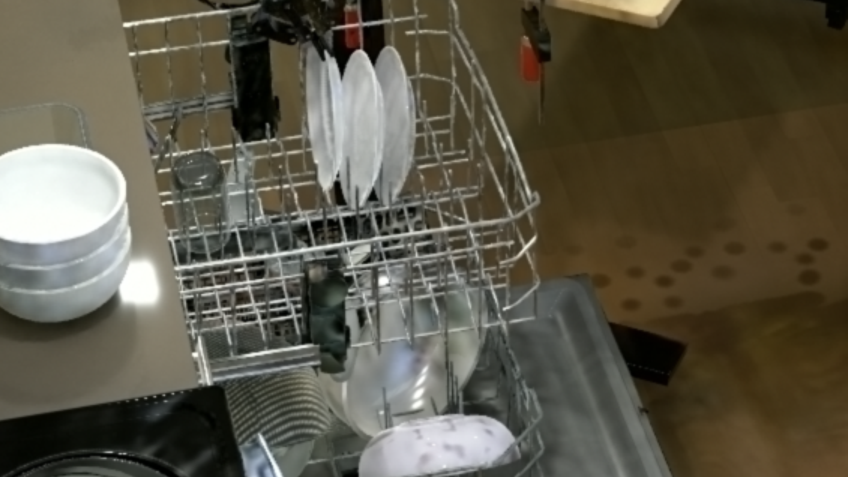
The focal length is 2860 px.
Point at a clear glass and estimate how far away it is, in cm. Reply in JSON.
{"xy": [203, 200], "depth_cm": 340.8}
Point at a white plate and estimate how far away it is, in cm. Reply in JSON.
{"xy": [329, 81], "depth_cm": 354.1}
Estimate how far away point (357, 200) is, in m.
3.461
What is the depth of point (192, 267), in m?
3.208
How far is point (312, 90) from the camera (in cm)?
363.3
